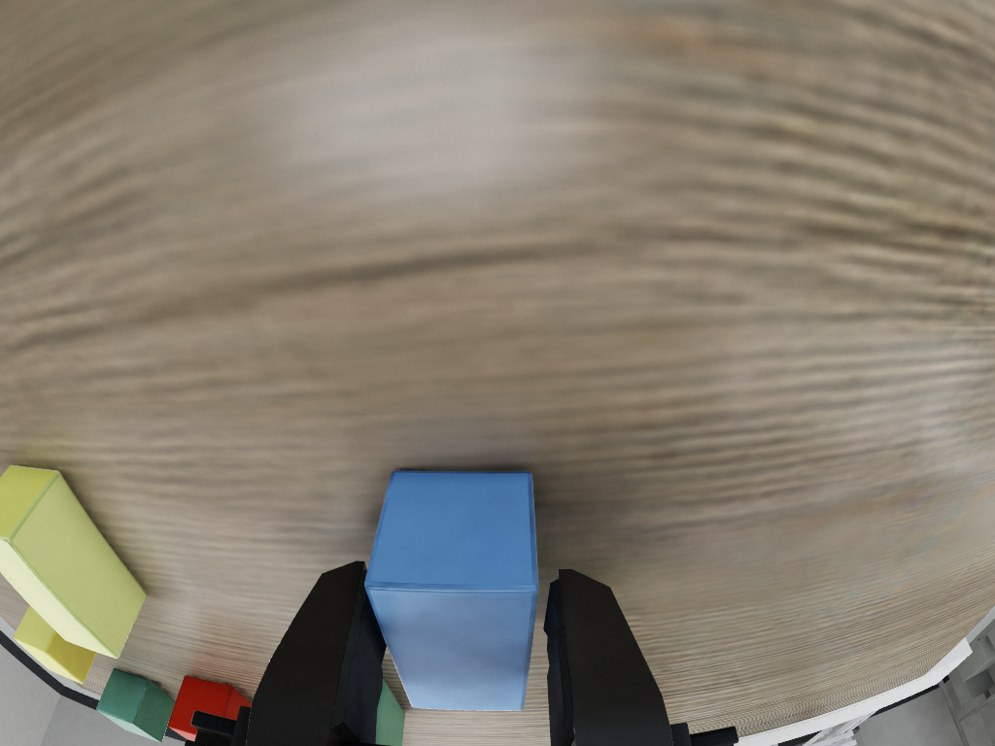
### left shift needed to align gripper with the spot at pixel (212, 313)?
Yes.

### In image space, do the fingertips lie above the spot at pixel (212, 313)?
No.

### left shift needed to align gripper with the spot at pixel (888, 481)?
No.

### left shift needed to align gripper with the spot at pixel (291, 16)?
Yes.

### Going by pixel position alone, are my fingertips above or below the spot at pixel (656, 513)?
Below.

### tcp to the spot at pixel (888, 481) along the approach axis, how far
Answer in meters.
0.012 meters.

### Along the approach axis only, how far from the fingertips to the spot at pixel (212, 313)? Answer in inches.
0.5 inches.

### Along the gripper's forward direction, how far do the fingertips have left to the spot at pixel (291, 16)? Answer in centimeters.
1.4 centimeters.

